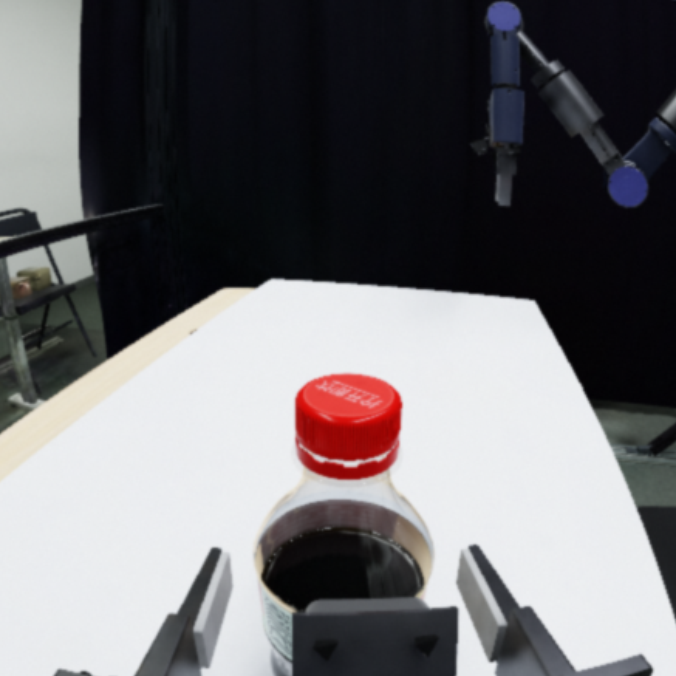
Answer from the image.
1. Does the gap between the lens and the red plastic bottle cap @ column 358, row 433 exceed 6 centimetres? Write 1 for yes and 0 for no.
1
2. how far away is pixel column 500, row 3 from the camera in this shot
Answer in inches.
About 24.1 inches.
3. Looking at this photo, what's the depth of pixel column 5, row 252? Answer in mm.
About 938 millimetres.
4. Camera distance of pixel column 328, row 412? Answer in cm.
About 12.0 centimetres.
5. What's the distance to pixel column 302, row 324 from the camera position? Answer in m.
About 0.667 metres.
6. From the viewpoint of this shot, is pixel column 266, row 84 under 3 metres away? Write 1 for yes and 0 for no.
1
